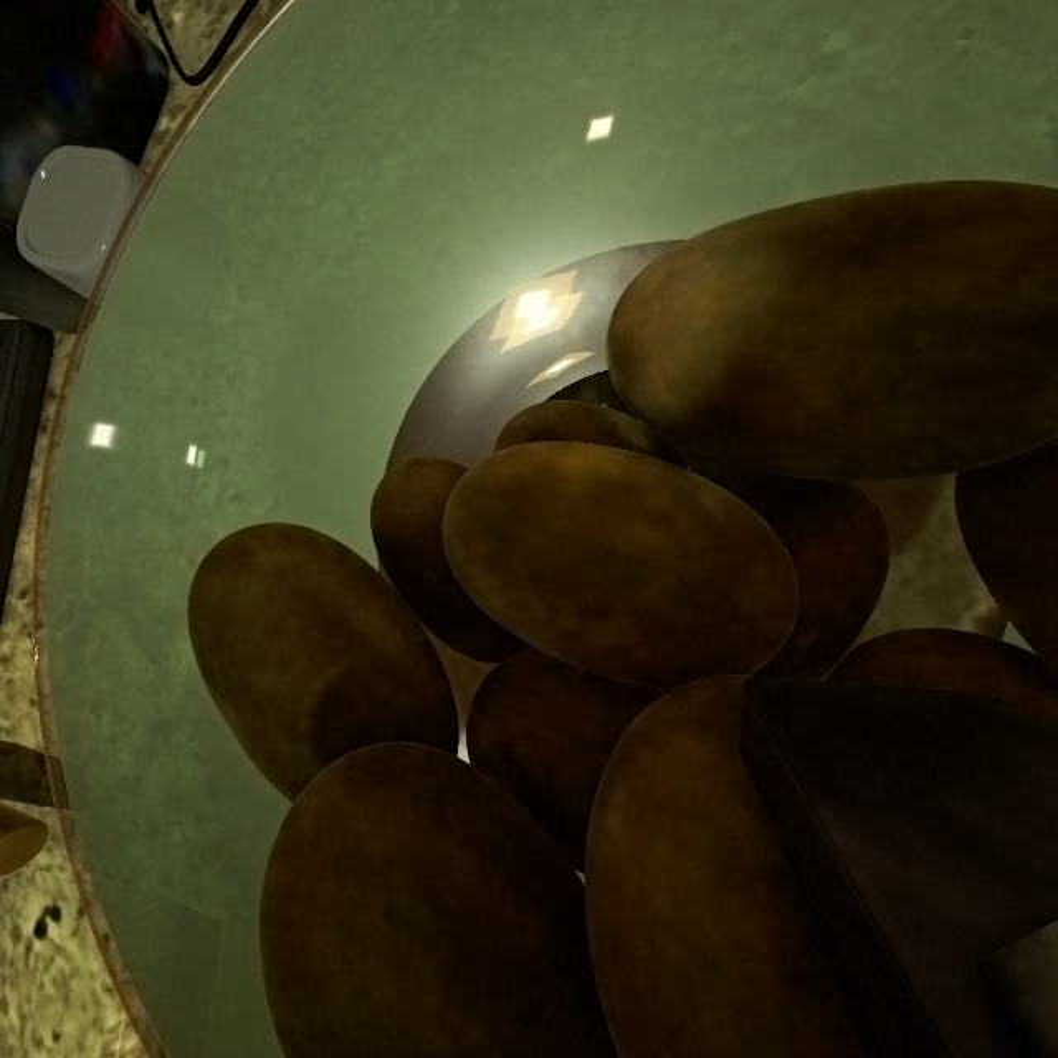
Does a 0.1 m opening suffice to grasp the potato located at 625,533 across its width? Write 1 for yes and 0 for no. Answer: 1
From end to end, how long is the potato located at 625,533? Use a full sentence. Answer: The estimated length of the potato located at 625,533 is 0.072 m.
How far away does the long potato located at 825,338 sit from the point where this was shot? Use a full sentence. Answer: Relative to the camera, the long potato located at 825,338 sits at a depth of 0.069 m.
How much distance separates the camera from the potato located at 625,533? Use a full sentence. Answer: The camera sees the potato located at 625,533 at a depth of 0.070 m.
